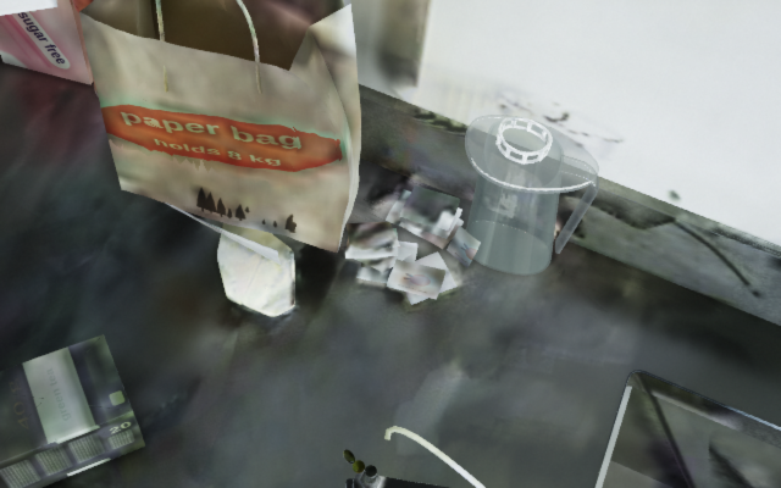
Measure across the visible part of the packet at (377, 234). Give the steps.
Real span ≈ 5.3 cm
Endpoints: (349, 237), (395, 233)
Span in pixels = √((395 - 349)² + (237 - 233)²) = 46 px
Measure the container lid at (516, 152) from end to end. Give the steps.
Real span ≈ 13.4 cm
Endpoints: (465, 140), (597, 173)
Span in pixels = √((597 - 465)² + (173 - 140)²) = 136 px
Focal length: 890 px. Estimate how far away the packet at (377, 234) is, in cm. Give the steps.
Distance from the camera = focal length · real span / span in pixels = 890 · 5.3 / 46 = 102.5 cm
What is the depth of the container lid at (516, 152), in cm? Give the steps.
Distance from the camera = focal length · real span / span in pixels = 890 · 13.4 / 136 = 87.7 cm
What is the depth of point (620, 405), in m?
0.970
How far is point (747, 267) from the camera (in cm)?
95.9
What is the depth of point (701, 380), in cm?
95.5
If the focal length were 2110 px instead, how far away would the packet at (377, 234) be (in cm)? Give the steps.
Distance from the camera = focal length · real span / span in pixels = 2110 · 5.3 / 46 = 243.1 cm
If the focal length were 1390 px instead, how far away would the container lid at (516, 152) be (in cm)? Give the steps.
Distance from the camera = focal length · real span / span in pixels = 1390 · 13.4 / 136 = 137.0 cm
